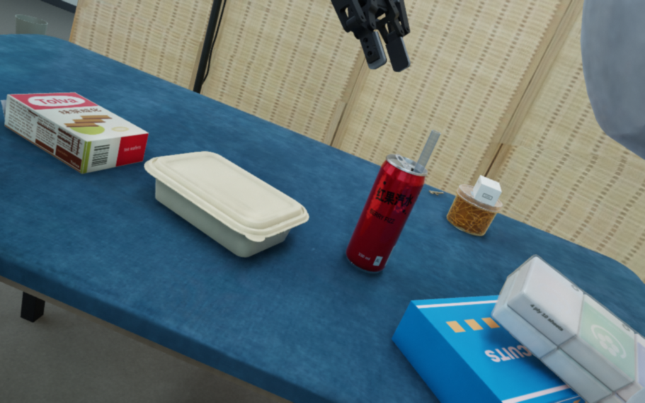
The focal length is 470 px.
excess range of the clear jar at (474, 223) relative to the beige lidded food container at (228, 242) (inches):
12.3
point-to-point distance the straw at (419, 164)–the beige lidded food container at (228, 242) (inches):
9.4
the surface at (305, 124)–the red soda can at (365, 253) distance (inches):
44.3
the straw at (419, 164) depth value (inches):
21.9
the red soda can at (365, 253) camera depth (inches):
23.3
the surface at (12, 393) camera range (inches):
42.9
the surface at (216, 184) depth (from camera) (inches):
22.5
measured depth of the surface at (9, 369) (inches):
44.9
